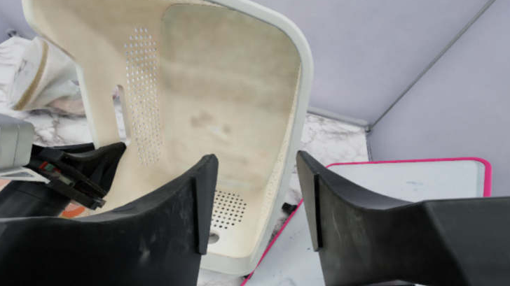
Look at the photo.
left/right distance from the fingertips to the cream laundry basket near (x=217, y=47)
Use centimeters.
left 6.6 cm
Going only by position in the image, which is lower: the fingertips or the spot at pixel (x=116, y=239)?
the spot at pixel (x=116, y=239)
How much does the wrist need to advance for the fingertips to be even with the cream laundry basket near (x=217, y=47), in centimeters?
26.4 cm
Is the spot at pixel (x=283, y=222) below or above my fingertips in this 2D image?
below
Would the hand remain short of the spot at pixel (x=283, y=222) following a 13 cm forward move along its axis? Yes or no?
no
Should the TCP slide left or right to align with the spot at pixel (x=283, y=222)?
right
